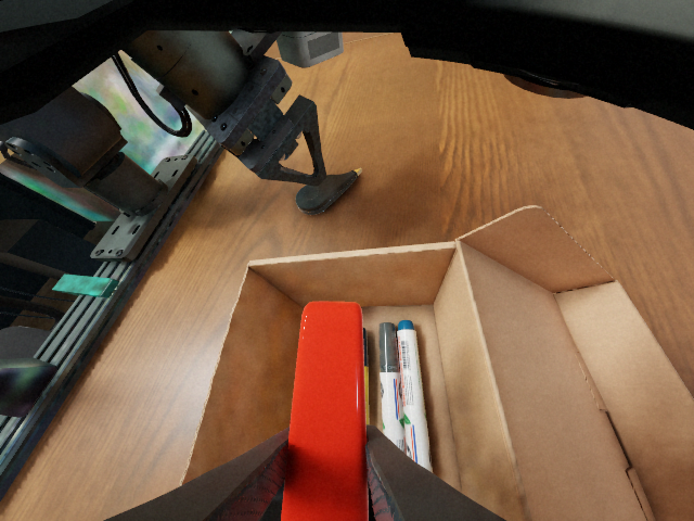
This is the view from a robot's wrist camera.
What's the depth of the white marker at column 409, row 384 in this frame? Answer in a sentence.
Its depth is about 166 millimetres.
What's the depth of the red stapler at column 323, row 419 in this frame? Answer in a sentence.
Its depth is about 59 millimetres.
What's the depth of the black correction tape at column 328, row 192 in this frame? Answer in a sentence.
Its depth is about 289 millimetres.
What's the depth of pixel column 483, row 381 in this frame? Answer in a sentence.
Its depth is about 100 millimetres.
What's the depth of pixel column 352, row 191 in this frame? Answer in a sentence.
Its depth is about 302 millimetres.
What's the depth of pixel column 114, row 252 in this frame? Answer in a sentence.
Its depth is about 289 millimetres.
Quick one: depth of pixel column 55, row 160? Tell me briefly.
Estimated at 225 millimetres.
